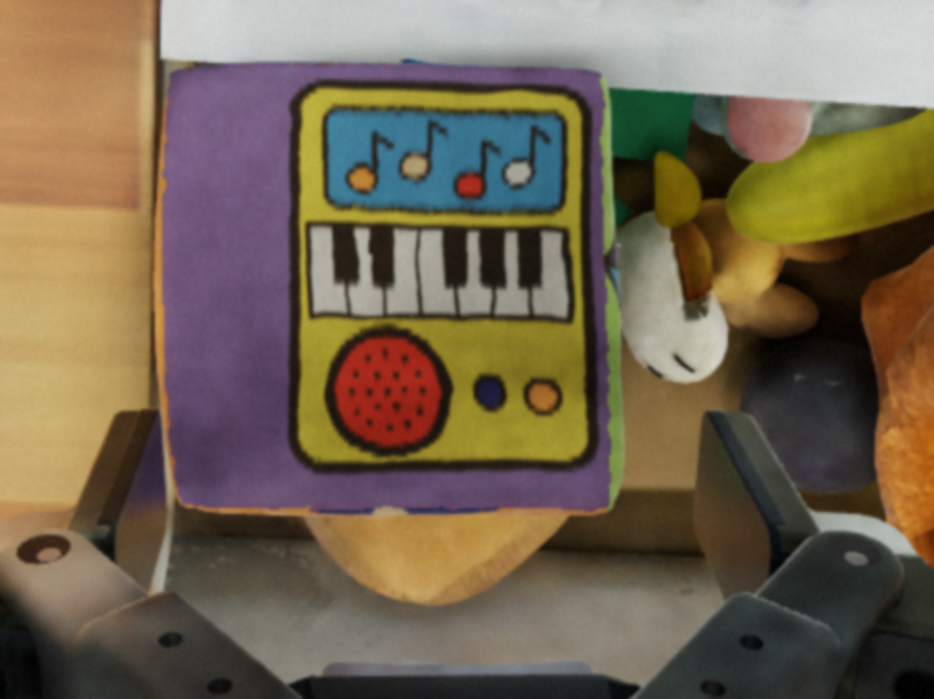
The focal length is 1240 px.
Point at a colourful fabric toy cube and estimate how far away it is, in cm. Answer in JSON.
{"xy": [419, 348], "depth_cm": 20.5}
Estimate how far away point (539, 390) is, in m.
0.21
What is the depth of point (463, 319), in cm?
20.6
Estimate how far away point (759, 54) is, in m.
0.22
